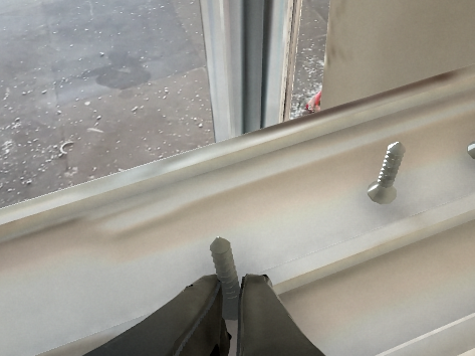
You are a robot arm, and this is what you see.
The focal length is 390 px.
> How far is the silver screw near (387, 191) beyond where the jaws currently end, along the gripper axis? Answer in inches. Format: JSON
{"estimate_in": 1.0}
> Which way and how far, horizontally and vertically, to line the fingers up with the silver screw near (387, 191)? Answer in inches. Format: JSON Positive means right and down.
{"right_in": 1.5, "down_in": -0.6}
